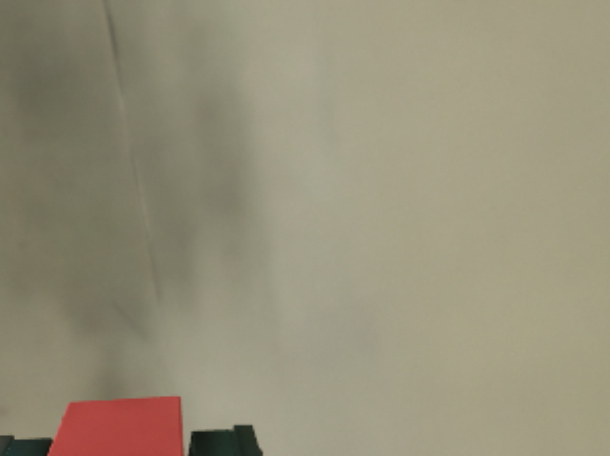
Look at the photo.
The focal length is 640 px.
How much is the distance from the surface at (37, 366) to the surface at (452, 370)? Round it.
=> 17 cm
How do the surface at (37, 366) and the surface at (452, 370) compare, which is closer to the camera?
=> the surface at (37, 366)
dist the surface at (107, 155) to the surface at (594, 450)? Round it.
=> 23 cm
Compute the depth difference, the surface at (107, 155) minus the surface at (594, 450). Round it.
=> -6 cm
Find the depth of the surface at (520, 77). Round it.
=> 27 cm
